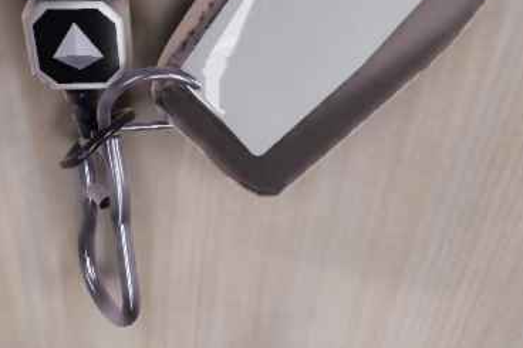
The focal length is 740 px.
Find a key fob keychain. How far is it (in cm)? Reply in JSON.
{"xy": [279, 81], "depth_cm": 13.0}
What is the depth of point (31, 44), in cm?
12.7
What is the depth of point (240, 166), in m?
0.14
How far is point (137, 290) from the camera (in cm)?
15.5
